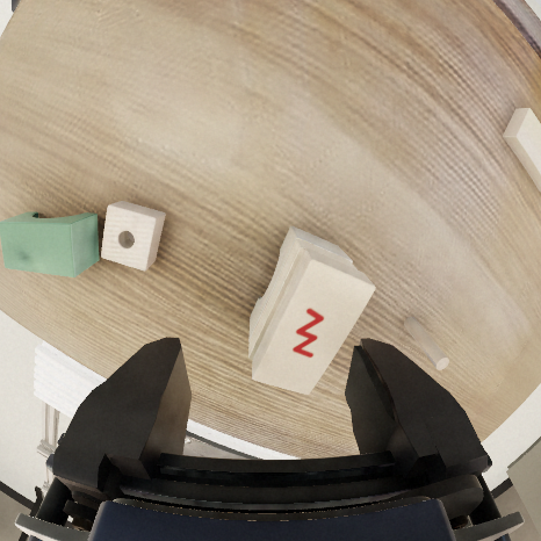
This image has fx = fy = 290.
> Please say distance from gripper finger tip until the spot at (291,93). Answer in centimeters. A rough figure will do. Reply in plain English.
The Euclidean distance from the gripper fingertips to the spot at (291,93) is 13 centimeters.
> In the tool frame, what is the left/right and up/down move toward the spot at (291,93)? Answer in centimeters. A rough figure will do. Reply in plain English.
To line the gripper up with the spot at (291,93) in its own frame, it should move 1 centimeter to the right and 10 centimeters up.
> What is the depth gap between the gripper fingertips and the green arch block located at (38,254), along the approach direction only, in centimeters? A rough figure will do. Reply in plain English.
Along where the gripper points, the separation between its tips and the green arch block located at (38,254) is 5 centimeters.
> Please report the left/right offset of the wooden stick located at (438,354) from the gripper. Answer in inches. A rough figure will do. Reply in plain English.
The TCP must translate sideways to align with the wooden stick located at (438,354), by 4 inches to the right.
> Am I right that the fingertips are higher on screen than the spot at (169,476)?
Yes.
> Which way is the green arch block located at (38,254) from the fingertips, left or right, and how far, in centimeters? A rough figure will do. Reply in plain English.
Lining my fingers up with the green arch block located at (38,254) takes a sideways move of 13 centimeters to the left.
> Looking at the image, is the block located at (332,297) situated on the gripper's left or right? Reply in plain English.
In this image, the block located at (332,297) sits on the gripper's right.
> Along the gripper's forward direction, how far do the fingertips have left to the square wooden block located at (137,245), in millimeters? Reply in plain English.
Projected onto the approach axis, the distance from the fingertips to the square wooden block located at (137,245) comes to 66 millimeters.
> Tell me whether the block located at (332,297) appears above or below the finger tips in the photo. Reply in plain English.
The block located at (332,297) appears above the finger tips in the photo.
